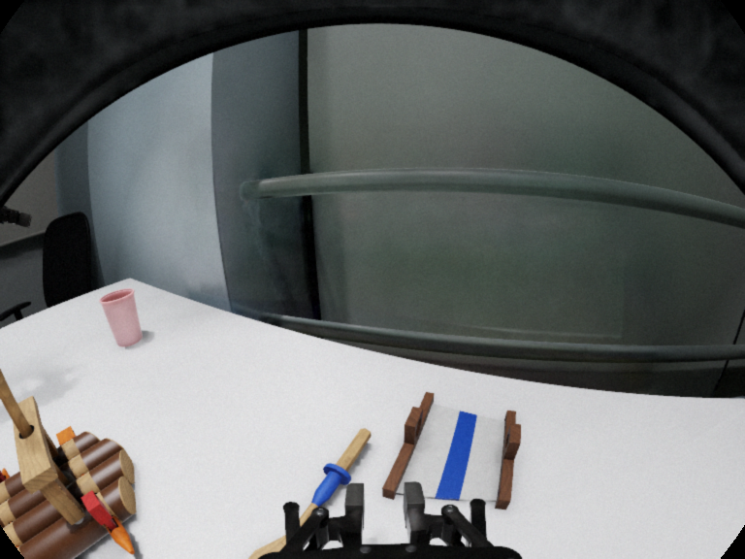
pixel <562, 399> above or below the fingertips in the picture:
above
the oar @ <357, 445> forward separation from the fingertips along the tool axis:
9.4 centimeters
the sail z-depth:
22.3 centimeters
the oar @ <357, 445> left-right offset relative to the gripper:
left 1.8 centimeters
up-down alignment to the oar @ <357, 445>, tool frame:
down 2.2 centimeters
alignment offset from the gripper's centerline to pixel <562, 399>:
right 20.0 centimeters, then down 1.6 centimeters
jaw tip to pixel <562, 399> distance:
24.7 centimeters
